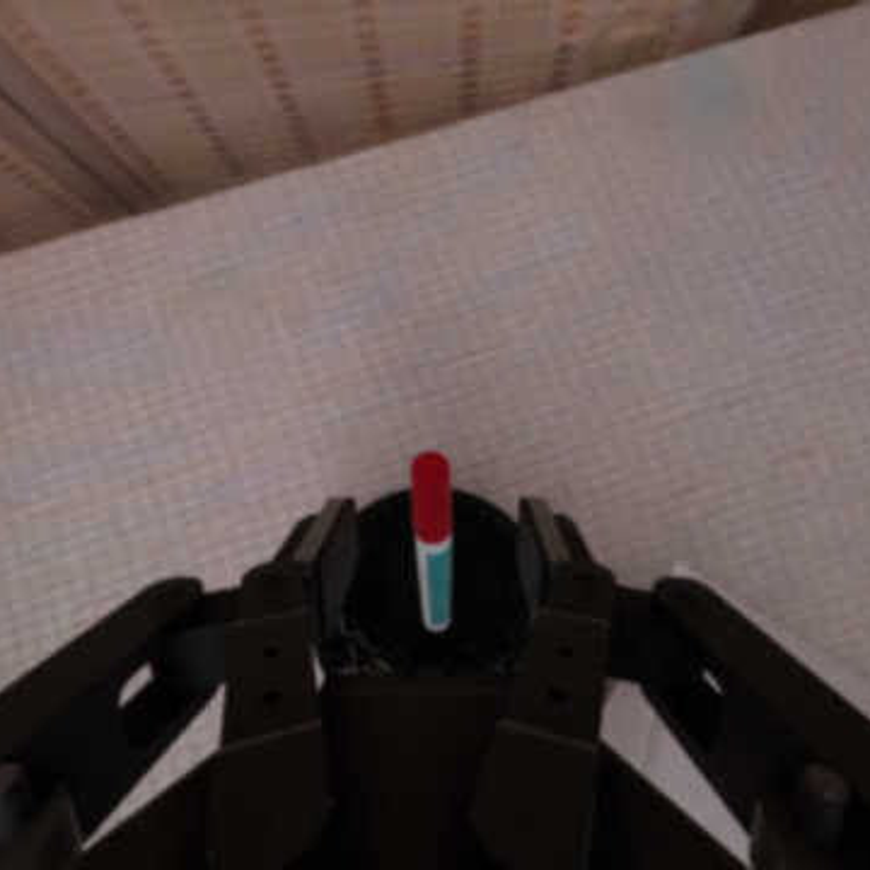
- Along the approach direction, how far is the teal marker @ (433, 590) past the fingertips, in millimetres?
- about 64 mm
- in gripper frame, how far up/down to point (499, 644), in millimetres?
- down by 95 mm
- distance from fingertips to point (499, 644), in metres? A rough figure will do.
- about 0.12 m
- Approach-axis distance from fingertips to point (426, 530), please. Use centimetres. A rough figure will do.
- about 3 cm
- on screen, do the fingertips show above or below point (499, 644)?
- above
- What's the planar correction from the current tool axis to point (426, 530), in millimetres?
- left by 5 mm, down by 17 mm
